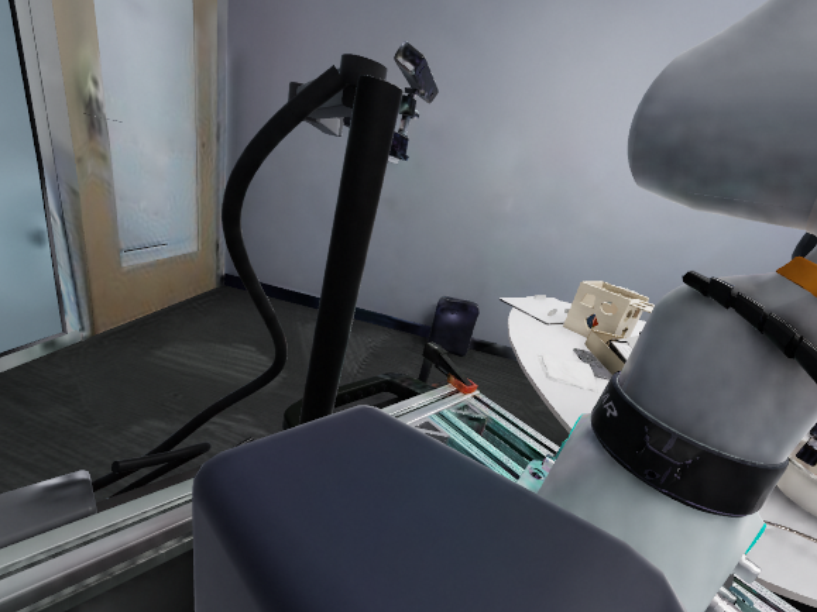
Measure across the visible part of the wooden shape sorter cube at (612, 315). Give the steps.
Real size ≈ 18.6 cm
Edge pixels: (573, 301), (636, 324)
Size in the image = √((636 − 573)² + (324 − 301)²) = 67 px
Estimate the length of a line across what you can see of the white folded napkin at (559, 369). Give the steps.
Real size ≈ 11.3 cm
Edge pixels: (539, 365), (593, 378)
Size in the image = √((593 − 539)² + (378 − 365)²) = 56 px
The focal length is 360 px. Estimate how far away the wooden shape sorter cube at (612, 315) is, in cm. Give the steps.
Depth = focal length × real size / size in the image = 360 × 18.6 / 67 = 99.9 cm
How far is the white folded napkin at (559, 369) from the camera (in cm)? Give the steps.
Depth = focal length × real size / size in the image = 360 × 11.3 / 56 = 72.6 cm
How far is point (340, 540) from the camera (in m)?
0.123
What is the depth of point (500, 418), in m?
0.469
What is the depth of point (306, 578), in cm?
11.0
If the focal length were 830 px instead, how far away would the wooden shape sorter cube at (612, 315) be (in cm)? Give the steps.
Depth = focal length × real size / size in the image = 830 × 18.6 / 67 = 230.4 cm
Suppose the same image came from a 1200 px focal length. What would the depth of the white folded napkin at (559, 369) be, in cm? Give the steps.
Depth = focal length × real size / size in the image = 1200 × 11.3 / 56 = 242.1 cm
